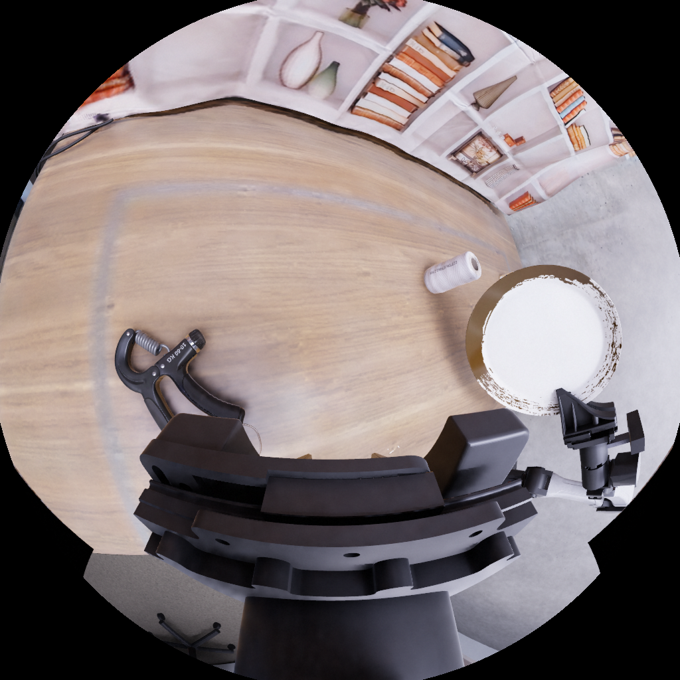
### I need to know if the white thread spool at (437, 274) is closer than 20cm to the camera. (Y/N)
N.

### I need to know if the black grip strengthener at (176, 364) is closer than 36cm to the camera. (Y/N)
Y.

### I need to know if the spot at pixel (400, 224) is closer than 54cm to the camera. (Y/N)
Y.

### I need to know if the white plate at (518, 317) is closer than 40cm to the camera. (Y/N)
Y.

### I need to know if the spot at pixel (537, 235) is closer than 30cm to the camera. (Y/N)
N.

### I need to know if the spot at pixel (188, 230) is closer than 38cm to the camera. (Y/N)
Y.

